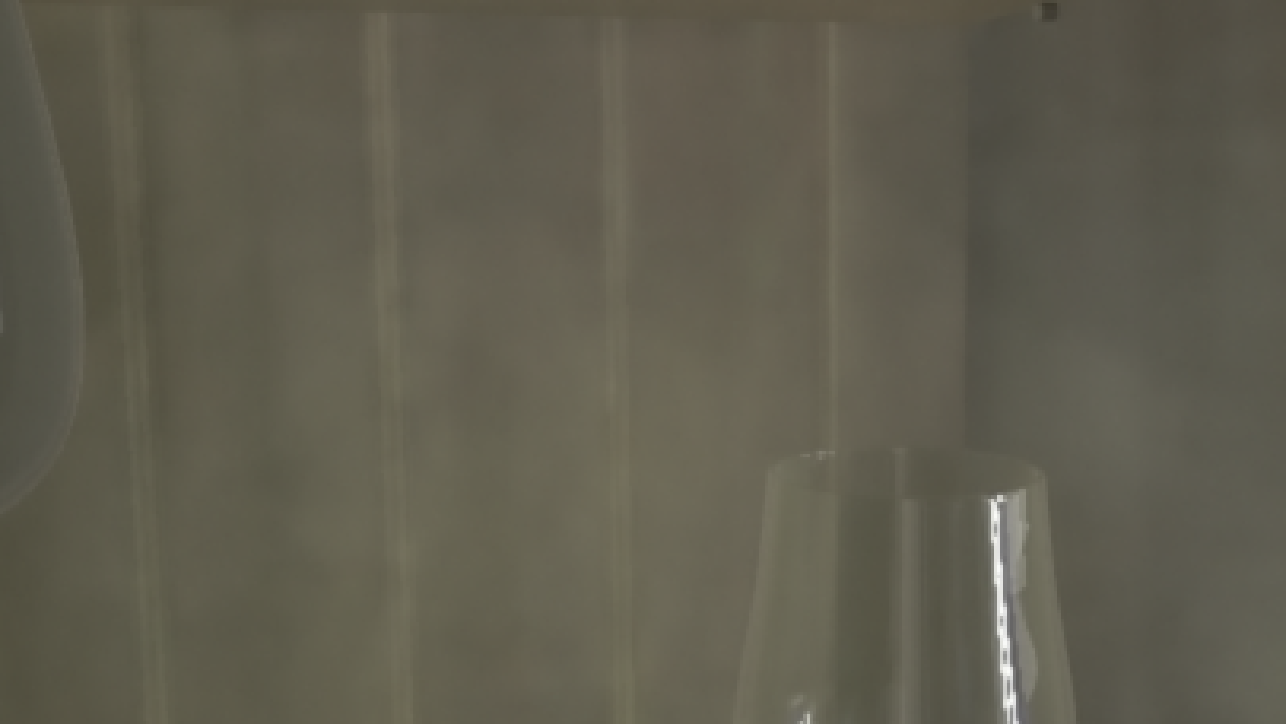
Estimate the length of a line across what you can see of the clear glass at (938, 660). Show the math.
True size ≈ 8.2 cm
Endpoints: (746, 632), (1072, 680)
Size in pixels = √((1072 - 746)² + (680 - 632)²) = 330 px
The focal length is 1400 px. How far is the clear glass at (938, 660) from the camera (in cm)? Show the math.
Distance = focal length · true size / size in pixels = 1400 · 8.2 / 330 = 34.8 cm
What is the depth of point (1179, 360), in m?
0.326
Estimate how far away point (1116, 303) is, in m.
0.351
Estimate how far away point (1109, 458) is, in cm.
35.7
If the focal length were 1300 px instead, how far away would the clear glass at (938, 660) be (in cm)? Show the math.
Distance = focal length · true size / size in pixels = 1300 · 8.2 / 330 = 32.3 cm
